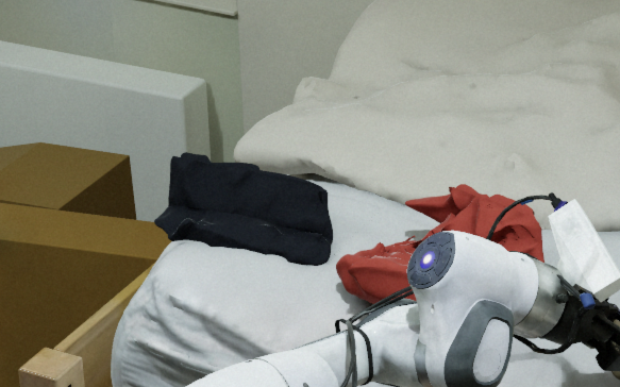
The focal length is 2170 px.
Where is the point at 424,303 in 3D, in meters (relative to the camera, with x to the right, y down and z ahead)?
(0.124, 0.119, 2.341)

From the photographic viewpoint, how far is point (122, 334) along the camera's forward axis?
9.615 feet

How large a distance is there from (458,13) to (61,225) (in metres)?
0.967

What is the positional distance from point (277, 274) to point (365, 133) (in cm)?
31.9

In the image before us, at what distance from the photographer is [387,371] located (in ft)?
7.917

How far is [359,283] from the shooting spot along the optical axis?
273.7cm

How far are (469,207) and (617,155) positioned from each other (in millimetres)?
288

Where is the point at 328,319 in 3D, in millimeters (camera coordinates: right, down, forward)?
(23, 162, 2789)

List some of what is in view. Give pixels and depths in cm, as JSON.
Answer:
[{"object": "dark navy folded cloth", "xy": [216, 211], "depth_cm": 295.8}]

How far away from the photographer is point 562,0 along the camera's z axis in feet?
11.530

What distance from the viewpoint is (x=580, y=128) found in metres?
3.071

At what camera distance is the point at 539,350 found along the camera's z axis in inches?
96.01

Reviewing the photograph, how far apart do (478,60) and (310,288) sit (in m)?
0.642

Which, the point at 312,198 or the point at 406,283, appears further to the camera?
the point at 312,198

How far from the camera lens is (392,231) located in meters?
2.963

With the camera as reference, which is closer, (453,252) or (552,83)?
(453,252)

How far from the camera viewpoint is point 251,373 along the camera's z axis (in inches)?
86.14

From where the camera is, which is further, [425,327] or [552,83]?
[552,83]
